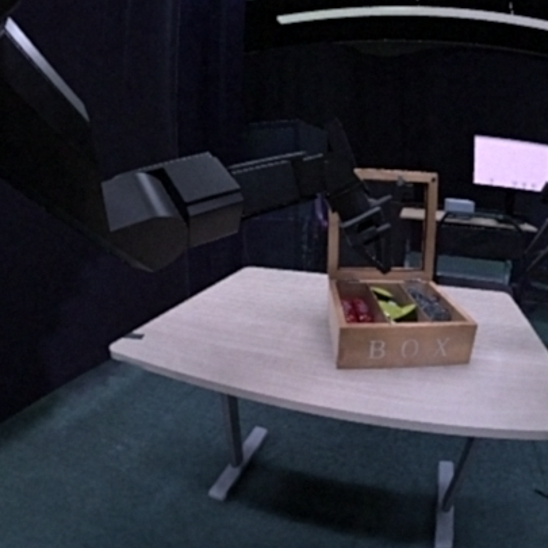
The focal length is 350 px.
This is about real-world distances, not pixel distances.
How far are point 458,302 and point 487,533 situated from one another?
2.310 ft

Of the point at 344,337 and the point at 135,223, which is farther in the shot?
the point at 344,337

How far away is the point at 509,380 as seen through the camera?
1.451 feet

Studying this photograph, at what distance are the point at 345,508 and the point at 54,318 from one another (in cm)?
122.9

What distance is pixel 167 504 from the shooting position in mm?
871

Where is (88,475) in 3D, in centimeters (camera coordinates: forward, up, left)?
(93.8, -68.7, 64.3)

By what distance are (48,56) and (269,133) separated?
138.3 cm

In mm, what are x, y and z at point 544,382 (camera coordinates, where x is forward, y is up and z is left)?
(420, -175, -433)

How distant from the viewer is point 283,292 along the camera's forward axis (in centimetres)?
87.2

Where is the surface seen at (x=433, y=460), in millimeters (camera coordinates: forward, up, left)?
(998, -650, -550)

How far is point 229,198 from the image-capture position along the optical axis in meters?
0.429

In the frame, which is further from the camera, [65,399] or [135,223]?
[65,399]

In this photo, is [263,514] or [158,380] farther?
[158,380]

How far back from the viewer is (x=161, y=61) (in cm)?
152.8

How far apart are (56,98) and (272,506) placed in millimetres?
1079

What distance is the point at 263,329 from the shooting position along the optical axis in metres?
0.670

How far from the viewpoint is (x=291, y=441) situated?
1163 mm

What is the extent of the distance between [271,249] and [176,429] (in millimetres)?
1338

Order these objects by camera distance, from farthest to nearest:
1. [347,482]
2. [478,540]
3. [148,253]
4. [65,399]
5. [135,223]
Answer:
[65,399] → [347,482] → [478,540] → [148,253] → [135,223]

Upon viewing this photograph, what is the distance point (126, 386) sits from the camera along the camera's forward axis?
148.4 centimetres

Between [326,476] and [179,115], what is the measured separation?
6.566 ft

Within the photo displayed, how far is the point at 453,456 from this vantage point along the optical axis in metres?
0.998

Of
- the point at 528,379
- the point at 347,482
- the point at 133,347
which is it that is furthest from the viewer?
the point at 347,482
